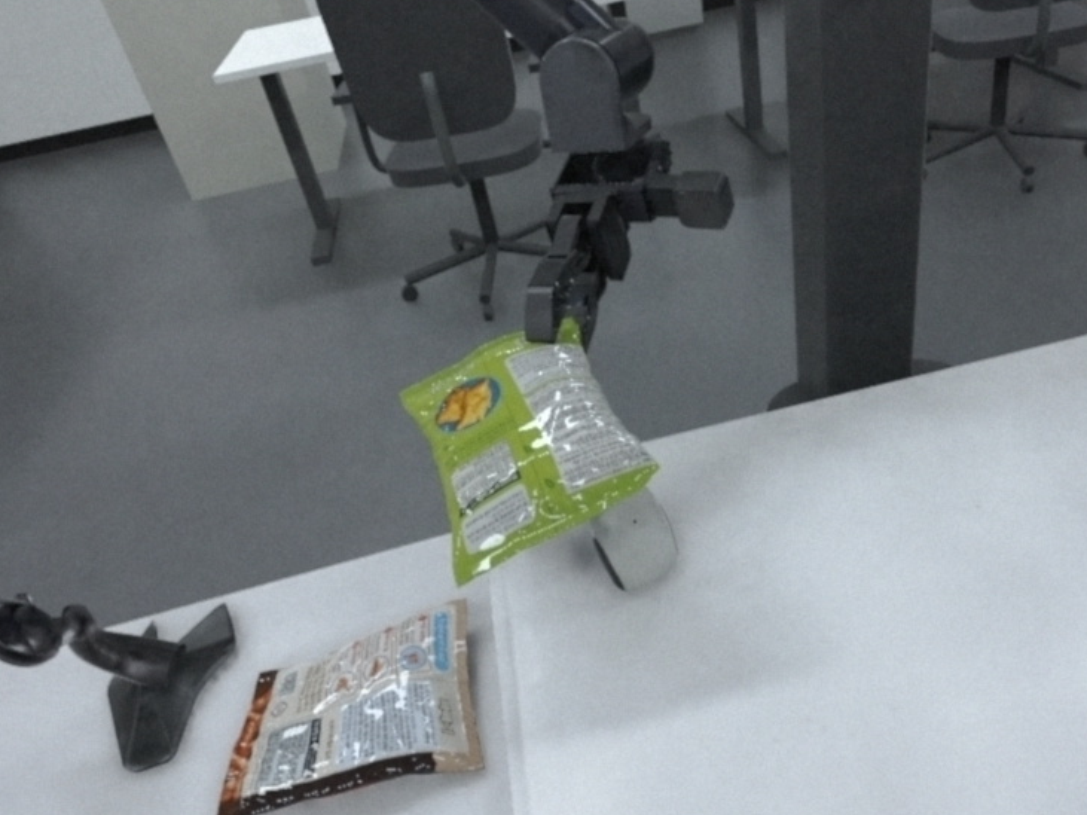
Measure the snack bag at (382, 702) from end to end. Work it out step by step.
Actual size ≈ 19.5 cm
Endpoints: (239, 733), (469, 684)
Apparent size = √((469 - 239)² + (733 - 684)²) = 235 px
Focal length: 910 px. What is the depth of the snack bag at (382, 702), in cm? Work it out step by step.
Distance = focal length · actual size / apparent size = 910 · 19.5 / 235 = 75.5 cm
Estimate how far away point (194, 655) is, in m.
0.84
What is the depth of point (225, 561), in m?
2.10
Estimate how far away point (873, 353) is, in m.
1.45
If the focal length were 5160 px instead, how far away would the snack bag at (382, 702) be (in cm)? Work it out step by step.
Distance = focal length · actual size / apparent size = 5160 · 19.5 / 235 = 428.2 cm
